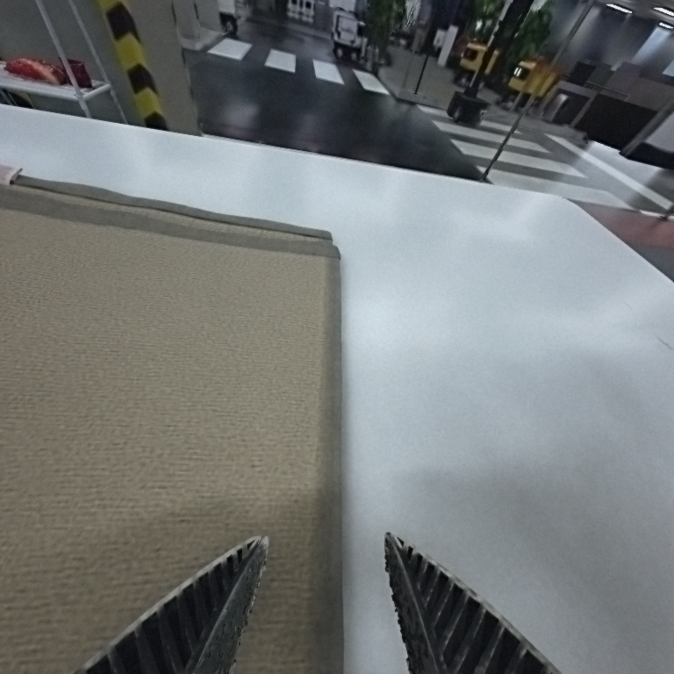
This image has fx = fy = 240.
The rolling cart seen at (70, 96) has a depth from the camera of 105.4cm.
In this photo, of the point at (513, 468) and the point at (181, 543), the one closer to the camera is the point at (181, 543).
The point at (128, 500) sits 9.2cm from the camera.
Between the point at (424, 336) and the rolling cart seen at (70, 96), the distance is 185.2cm.
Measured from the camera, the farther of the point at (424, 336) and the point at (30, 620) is the point at (424, 336).
